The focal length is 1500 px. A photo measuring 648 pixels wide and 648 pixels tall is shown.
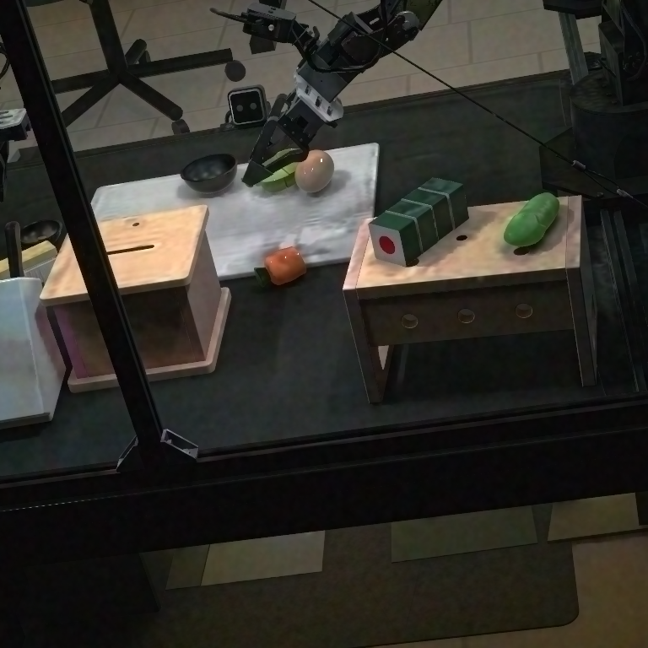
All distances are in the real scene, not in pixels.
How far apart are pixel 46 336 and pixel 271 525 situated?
0.989 feet

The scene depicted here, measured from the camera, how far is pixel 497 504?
1340mm

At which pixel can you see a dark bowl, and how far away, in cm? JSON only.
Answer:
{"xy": [207, 169], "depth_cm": 182.3}

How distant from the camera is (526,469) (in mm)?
1317

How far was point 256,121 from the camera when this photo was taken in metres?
1.95

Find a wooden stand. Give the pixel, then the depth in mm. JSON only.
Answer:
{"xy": [487, 277], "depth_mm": 1270}

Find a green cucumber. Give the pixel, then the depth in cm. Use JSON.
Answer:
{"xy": [541, 213], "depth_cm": 129.6}

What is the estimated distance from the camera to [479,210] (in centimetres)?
136.9

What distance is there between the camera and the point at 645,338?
1.33m

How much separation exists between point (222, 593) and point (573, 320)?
3.972 ft

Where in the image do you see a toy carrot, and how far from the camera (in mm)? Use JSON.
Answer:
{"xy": [287, 267], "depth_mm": 1566}

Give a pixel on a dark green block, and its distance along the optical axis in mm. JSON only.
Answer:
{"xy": [455, 192], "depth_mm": 1334}

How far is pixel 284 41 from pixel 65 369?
0.40 m

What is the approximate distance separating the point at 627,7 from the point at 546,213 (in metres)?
0.31

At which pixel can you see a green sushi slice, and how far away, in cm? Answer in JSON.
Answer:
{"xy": [426, 197], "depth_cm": 133.2}

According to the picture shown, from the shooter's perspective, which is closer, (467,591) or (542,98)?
(542,98)

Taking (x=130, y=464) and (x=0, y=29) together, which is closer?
(x=0, y=29)

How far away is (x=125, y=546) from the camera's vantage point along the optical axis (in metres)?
1.39

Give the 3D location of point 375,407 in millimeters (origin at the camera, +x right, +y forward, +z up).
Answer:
(47, 1358, -76)

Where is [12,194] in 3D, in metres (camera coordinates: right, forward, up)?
(-0.402, 1.932, 0.167)

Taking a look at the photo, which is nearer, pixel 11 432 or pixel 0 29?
pixel 0 29

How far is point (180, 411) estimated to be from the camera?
142.0cm

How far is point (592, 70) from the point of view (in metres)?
1.89
